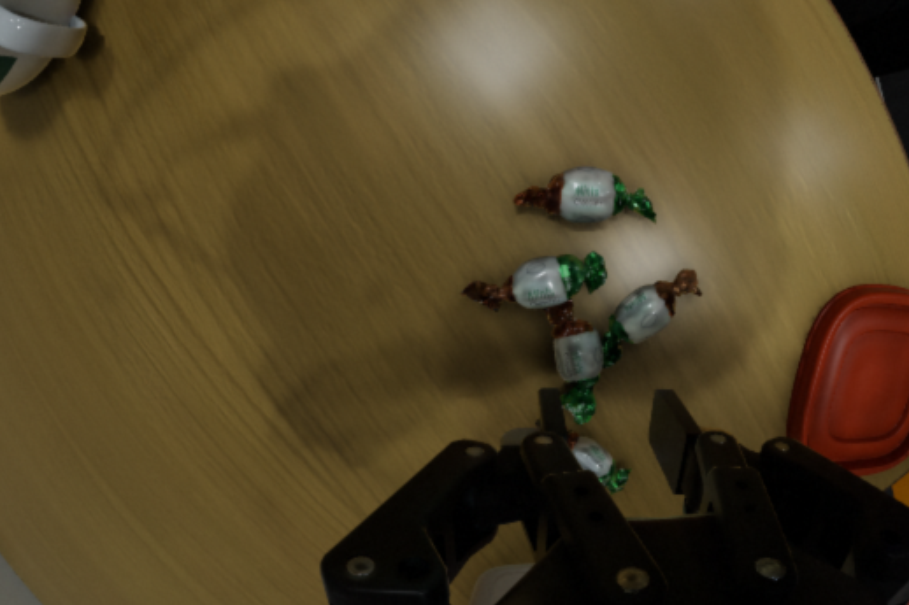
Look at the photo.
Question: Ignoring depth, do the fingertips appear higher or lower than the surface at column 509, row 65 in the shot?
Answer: lower

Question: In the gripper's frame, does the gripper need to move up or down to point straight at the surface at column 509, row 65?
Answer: up

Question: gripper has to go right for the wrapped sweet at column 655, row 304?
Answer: yes

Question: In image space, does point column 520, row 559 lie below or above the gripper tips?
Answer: below

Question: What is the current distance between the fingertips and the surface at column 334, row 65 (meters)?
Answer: 0.187 m

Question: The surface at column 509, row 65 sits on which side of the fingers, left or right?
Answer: left

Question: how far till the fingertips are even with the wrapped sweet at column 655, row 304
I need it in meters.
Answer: 0.036 m

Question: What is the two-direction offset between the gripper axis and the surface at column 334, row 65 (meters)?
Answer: left by 0.113 m, up by 0.140 m

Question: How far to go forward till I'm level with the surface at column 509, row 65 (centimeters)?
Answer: 5.2 cm

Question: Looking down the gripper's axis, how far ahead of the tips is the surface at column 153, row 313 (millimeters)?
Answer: 51 mm

